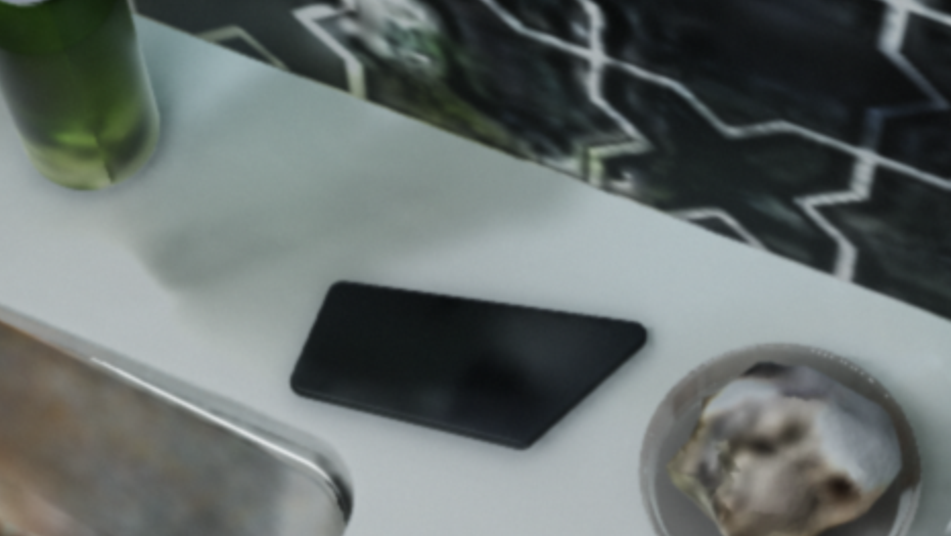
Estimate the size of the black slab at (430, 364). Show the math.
True size ~ 11.9 cm
Opposite edges: (302, 346), (596, 388)
Size in pixels = sqrt((596 - 302)**2 + (388 - 346)**2) = 297 px
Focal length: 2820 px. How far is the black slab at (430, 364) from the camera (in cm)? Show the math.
Depth = focal length * true size / size in pixels = 2820 * 11.9 / 297 = 113.0 cm
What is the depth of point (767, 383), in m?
1.060
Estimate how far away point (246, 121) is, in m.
1.184
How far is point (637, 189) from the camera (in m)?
1.145
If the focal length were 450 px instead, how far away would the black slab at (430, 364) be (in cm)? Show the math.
Depth = focal length * true size / size in pixels = 450 * 11.9 / 297 = 18.0 cm
